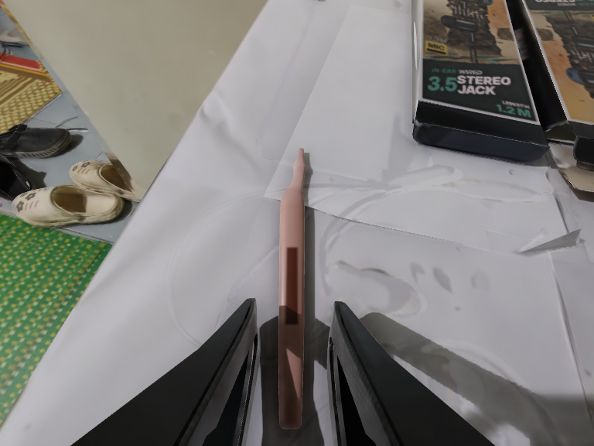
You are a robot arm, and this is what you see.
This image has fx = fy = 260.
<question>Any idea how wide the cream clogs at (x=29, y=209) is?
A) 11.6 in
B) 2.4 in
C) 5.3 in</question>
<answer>C</answer>
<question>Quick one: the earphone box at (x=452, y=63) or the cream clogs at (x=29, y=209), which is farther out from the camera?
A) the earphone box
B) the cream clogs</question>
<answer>B</answer>
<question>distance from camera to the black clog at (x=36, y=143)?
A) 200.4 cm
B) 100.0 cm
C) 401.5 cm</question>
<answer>B</answer>
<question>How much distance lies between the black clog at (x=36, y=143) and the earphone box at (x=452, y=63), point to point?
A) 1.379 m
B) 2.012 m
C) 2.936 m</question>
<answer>A</answer>
